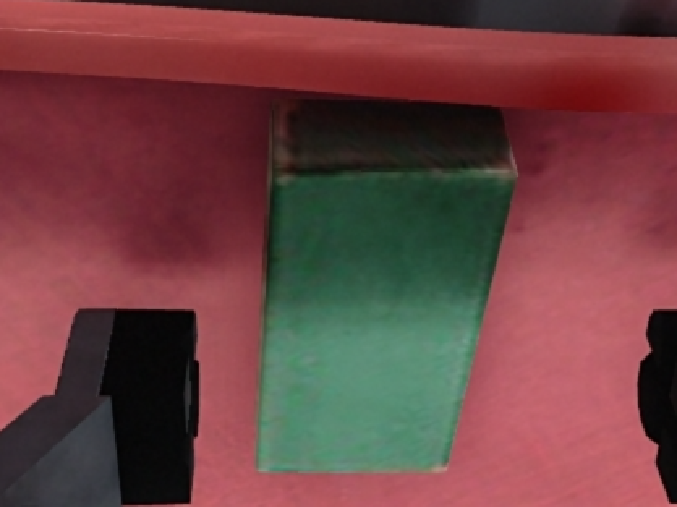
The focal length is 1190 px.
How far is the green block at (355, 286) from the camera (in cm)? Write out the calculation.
Actual size ≈ 2.9 cm
Edge pixels: (260, 281), (488, 293)
Size in the image = √((488 - 260)² + (293 - 281)²) = 228 px
Distance from the camera = focal length · actual size / size in the image = 1190 · 2.9 / 228 = 15.1 cm
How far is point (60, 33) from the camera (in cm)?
12.1
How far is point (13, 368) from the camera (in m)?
0.181
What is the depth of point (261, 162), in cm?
15.4
